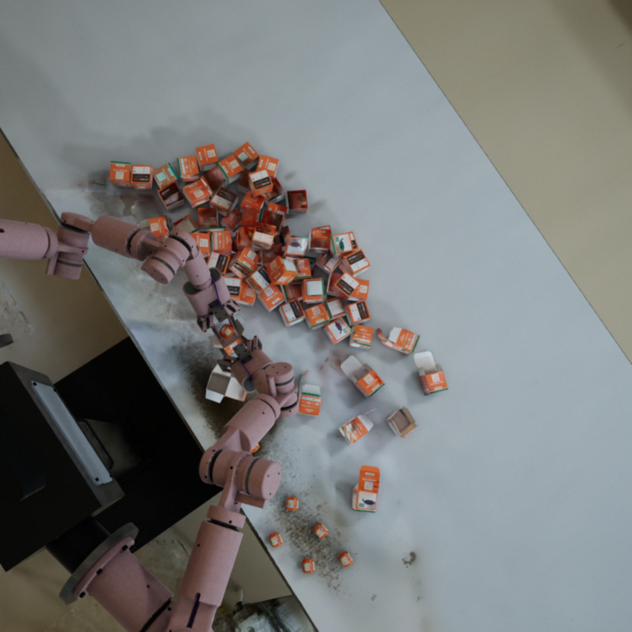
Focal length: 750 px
the orange box seen at (309,407) camera distance:
181 cm
measured depth of the closed box seen at (170,200):
186 cm
more remote of the spot at pixel (161,390) and the spot at pixel (365,328):
The spot at pixel (161,390)
the spot at pixel (353,493) z-depth:
182 cm
the orange box seen at (309,407) / the closed box seen at (170,200) distance:
62 cm
